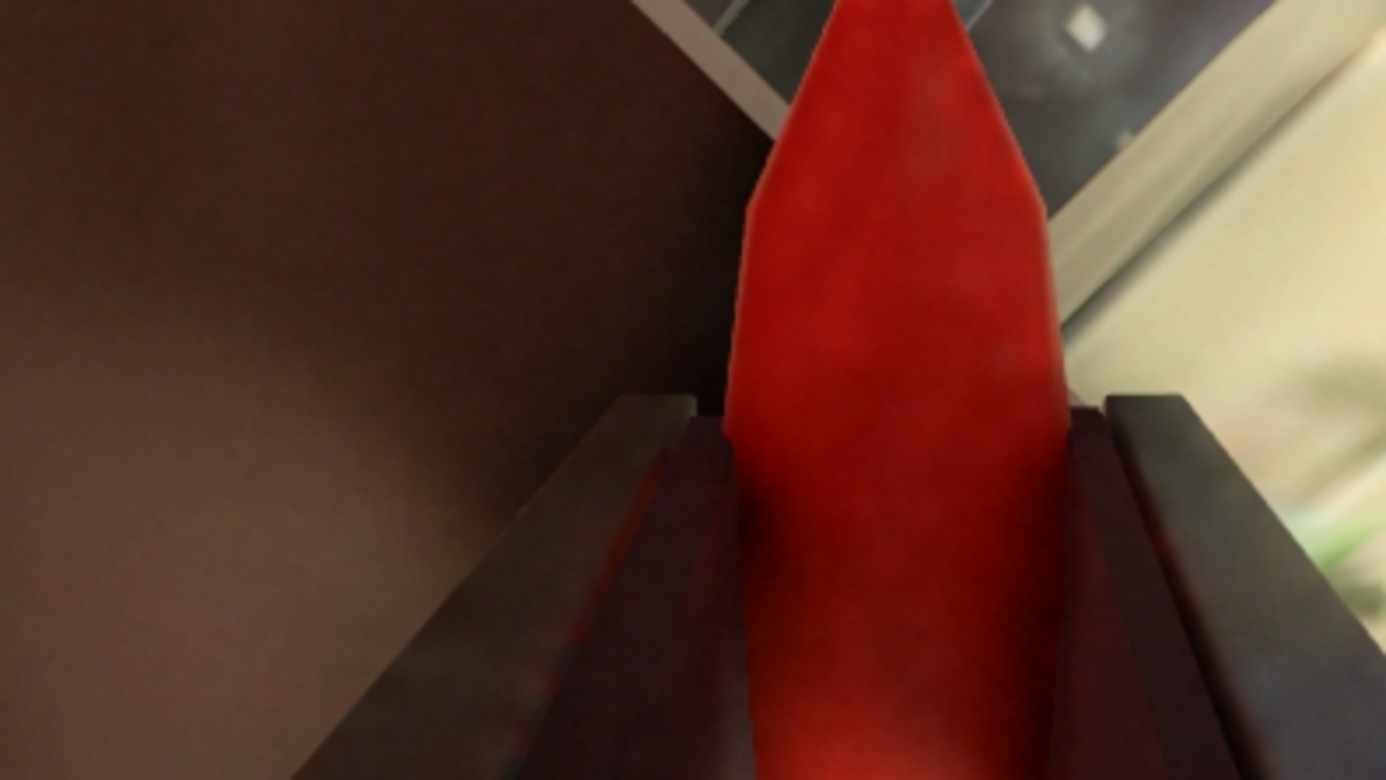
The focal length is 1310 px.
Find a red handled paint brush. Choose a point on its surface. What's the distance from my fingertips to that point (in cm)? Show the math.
Where the fingertips would meet: at (897, 600), depth ≈ 7.4 cm
Red handled paint brush: at (901, 260), depth ≈ 5.8 cm
Ahead = object depth − fingertip depth = 5.8 − 7.4 = -1.6 cm
Right of the fingertips ≈ -0.1 cm
Down from the fingertips ≈ -1.6 cm
Distance = √(ahead² + right² + down²) = √((-1.6)² + (-0.1)² + (-1.6)²) = 2.3 cm
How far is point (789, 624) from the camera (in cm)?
6.7
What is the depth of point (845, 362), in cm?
6.0
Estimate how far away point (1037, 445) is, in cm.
6.3
